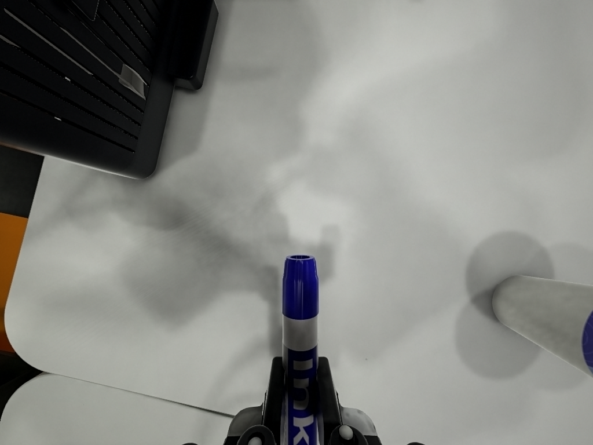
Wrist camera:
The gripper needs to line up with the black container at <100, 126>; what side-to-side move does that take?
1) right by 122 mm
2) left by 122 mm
2
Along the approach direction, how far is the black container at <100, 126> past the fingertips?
16 mm.
